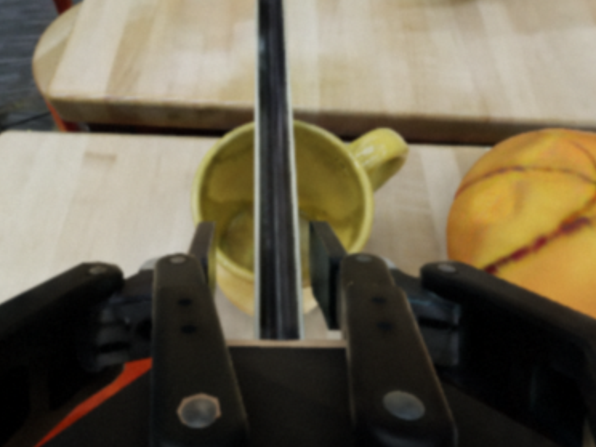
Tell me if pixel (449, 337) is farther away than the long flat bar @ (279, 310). No
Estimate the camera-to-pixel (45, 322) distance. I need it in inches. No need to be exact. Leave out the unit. 3
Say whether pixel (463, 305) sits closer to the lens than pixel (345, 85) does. Yes
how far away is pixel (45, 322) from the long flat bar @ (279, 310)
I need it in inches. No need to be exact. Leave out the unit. 3
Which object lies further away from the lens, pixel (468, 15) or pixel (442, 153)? pixel (468, 15)
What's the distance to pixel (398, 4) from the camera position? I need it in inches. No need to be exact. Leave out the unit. 16
